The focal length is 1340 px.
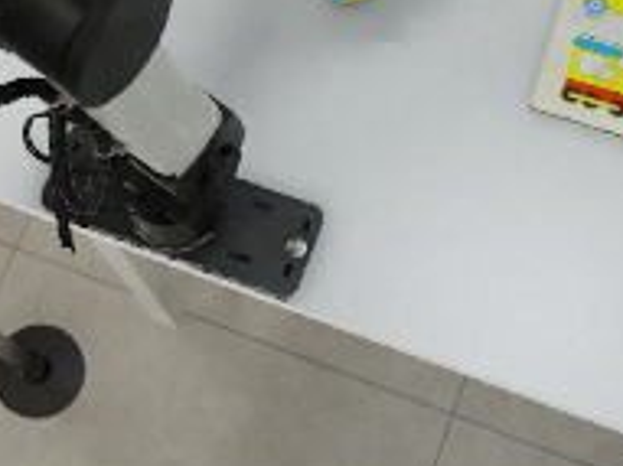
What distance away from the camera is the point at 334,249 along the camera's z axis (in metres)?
0.956

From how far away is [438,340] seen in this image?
0.935m

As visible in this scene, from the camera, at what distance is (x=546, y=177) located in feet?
3.158

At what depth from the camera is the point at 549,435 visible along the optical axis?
64.86 inches

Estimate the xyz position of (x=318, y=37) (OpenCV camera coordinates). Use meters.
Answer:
(0.005, -0.147, 1.000)

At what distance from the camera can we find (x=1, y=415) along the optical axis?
1.685 metres

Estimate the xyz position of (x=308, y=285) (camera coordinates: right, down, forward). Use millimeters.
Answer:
(-3, 36, 950)

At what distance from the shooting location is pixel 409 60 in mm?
992

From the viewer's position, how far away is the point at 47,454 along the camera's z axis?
1669 millimetres

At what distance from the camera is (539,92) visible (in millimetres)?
973

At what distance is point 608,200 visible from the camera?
956mm
